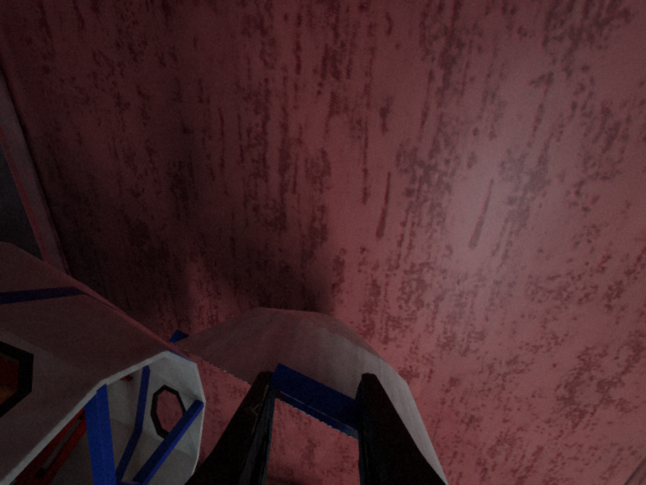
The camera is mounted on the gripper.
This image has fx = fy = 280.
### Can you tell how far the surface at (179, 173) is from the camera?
Roughly 28.6 centimetres

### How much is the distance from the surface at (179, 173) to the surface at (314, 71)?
Roughly 16.7 centimetres

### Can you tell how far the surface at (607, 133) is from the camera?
Roughly 21.4 centimetres

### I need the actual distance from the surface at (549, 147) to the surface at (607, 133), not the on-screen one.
Roughly 3.9 centimetres

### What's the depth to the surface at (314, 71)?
Roughly 23.2 centimetres

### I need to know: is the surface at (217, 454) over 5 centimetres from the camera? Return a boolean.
True

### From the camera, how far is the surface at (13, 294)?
Roughly 16.6 centimetres

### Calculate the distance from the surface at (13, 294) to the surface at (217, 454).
Roughly 19.4 centimetres

